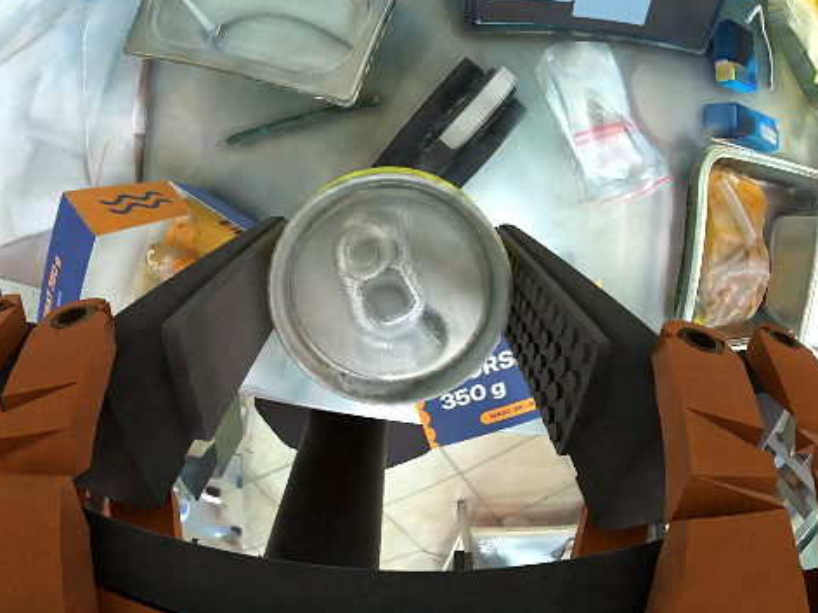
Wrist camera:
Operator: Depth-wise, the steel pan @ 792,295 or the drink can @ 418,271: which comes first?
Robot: It's the drink can.
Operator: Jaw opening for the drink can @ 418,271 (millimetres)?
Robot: I'd estimate 51 mm.
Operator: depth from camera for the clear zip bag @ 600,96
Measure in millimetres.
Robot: I'd say 257 mm.
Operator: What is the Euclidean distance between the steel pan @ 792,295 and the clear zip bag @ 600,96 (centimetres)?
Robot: Estimated: 31.3 cm.
